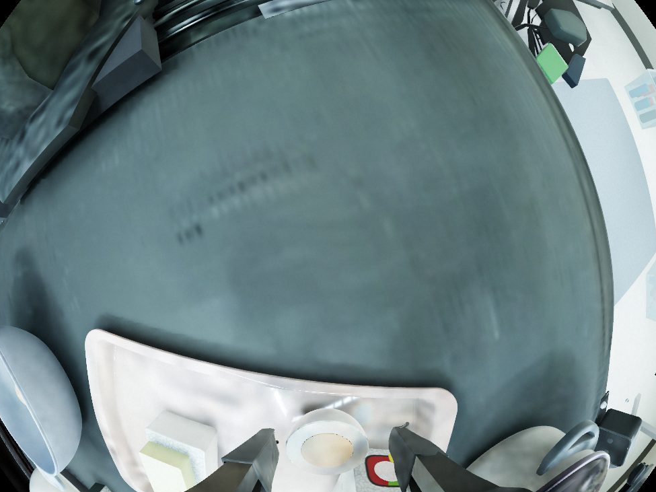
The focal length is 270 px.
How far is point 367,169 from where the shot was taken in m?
0.12

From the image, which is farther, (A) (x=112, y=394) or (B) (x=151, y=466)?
(A) (x=112, y=394)

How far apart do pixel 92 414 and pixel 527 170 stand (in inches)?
13.42

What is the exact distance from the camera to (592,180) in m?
0.12

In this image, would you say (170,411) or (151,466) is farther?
(170,411)

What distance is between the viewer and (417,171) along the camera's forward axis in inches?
4.77

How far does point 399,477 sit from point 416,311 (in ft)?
0.25

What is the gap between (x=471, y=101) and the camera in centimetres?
12.1

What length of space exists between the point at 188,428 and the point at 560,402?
0.817 ft

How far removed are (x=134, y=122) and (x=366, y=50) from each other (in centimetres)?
13.8

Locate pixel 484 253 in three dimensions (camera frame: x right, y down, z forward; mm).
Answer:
(79, 4, 122)

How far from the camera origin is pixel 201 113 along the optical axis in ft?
0.39

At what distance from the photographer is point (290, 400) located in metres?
0.12

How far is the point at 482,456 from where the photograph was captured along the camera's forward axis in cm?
11.7

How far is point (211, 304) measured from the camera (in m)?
0.12

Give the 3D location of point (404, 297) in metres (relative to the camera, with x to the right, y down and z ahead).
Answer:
(0.036, 0.024, 0.122)
